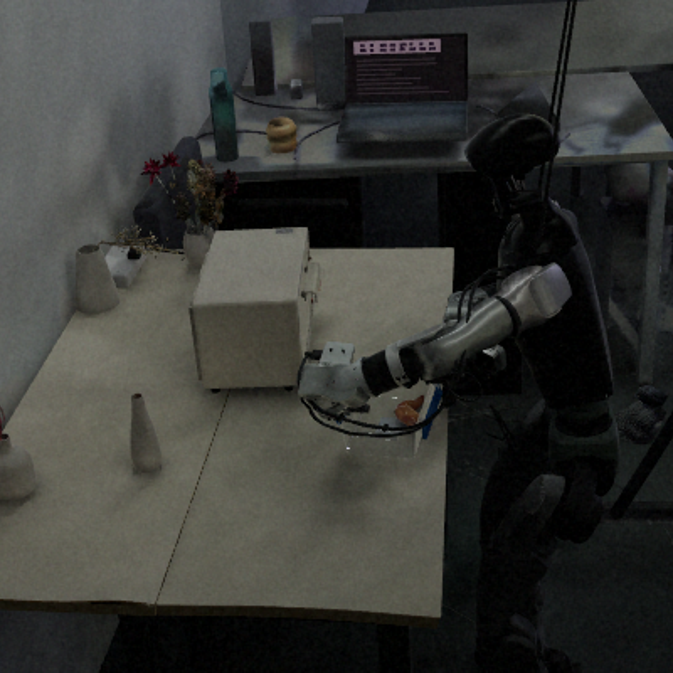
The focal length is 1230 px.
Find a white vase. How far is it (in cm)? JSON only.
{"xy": [100, 291], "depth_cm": 246.1}
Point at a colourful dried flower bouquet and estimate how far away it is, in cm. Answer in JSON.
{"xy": [209, 194], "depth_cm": 244.8}
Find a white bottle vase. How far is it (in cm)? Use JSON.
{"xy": [5, 480], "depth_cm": 189.7}
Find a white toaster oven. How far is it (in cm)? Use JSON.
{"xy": [239, 327], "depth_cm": 209.2}
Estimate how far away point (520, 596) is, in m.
2.090
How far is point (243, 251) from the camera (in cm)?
225.3
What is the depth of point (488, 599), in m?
2.104
